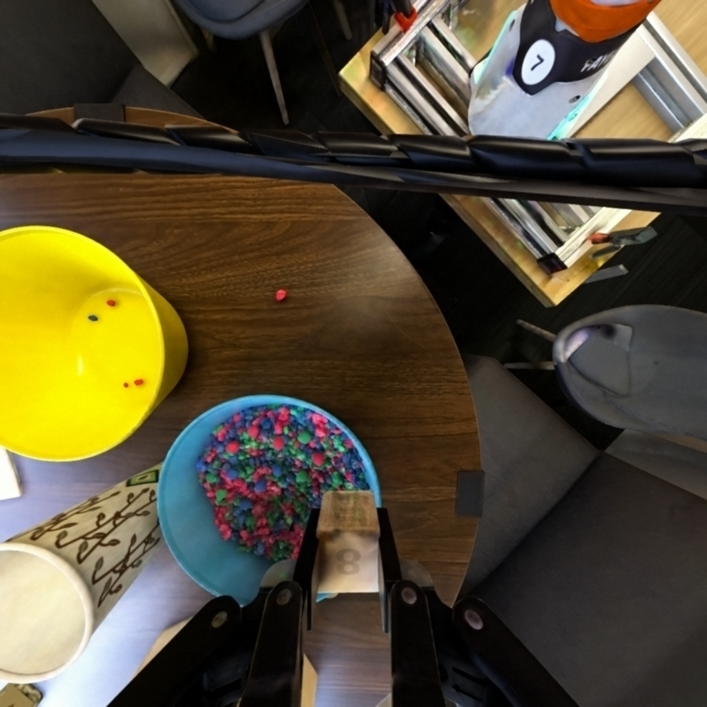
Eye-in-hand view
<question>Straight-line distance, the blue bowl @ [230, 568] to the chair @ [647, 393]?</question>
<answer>Just about 125.4 cm.</answer>
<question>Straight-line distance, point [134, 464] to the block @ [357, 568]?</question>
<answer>Just about 28.0 cm.</answer>
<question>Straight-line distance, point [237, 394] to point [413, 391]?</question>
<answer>Just about 18.3 cm.</answer>
